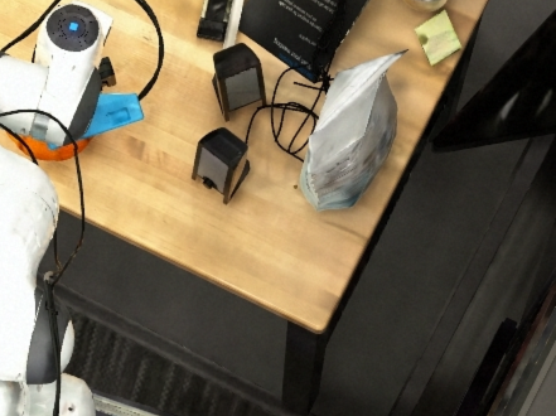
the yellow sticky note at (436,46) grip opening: 0.05 m
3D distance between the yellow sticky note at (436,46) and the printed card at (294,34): 0.20 m
